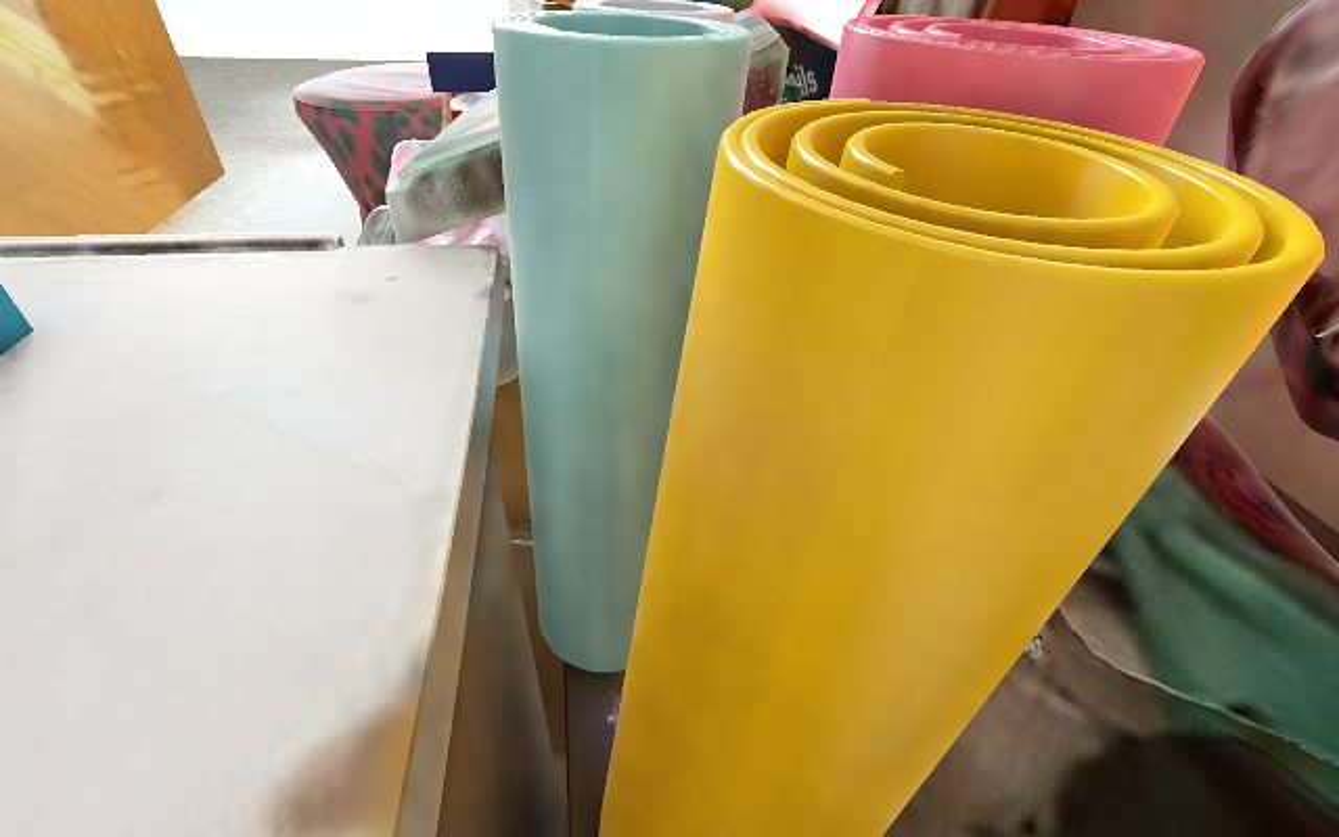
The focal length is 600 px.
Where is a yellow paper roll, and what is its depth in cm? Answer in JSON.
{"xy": [1003, 381], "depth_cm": 5.2}
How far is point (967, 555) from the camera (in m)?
0.062
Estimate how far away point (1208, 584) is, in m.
0.169
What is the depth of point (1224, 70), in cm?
30.6
